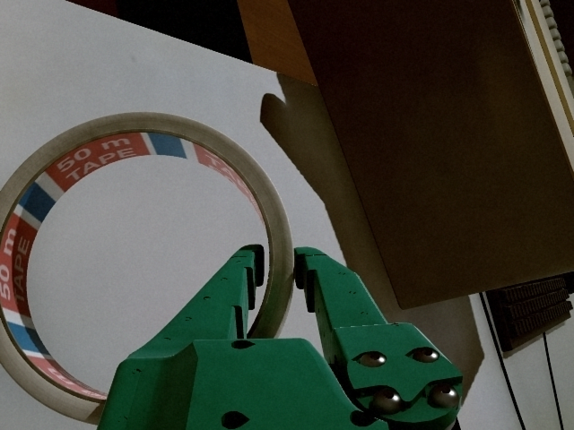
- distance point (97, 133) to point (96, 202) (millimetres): 91
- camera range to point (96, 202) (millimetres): 284
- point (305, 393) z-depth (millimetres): 114
